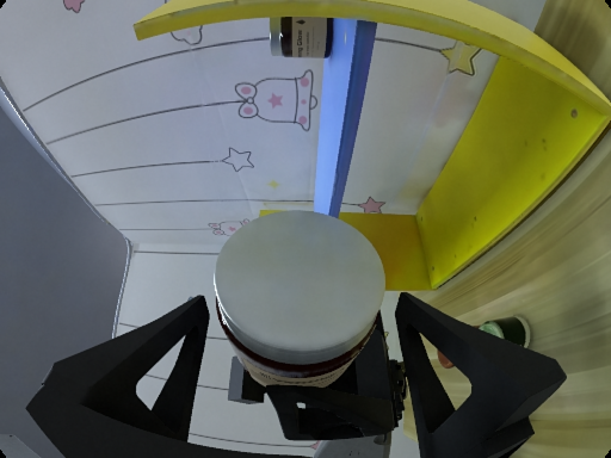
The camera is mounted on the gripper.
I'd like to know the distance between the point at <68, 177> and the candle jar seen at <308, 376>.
Roughly 86.6 cm in a straight line.
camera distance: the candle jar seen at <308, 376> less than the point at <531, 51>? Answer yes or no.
Yes
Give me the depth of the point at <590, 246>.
Maybe 16.3 cm.
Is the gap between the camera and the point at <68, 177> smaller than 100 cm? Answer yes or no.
Yes
